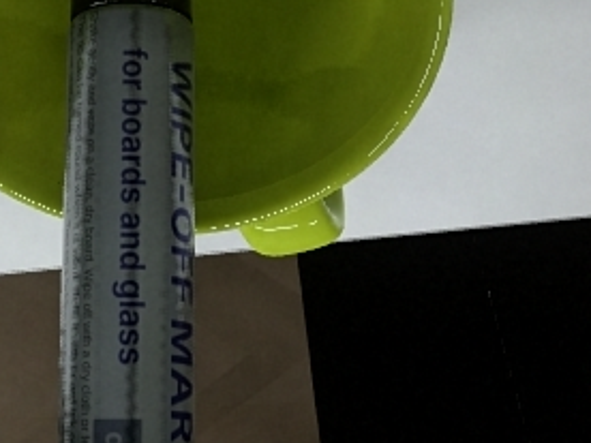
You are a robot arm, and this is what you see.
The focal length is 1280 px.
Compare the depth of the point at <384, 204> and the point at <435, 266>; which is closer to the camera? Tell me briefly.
the point at <384, 204>

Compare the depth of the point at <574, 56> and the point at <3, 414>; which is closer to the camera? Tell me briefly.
the point at <574, 56>

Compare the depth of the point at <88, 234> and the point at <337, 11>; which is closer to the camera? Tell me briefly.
the point at <88, 234>

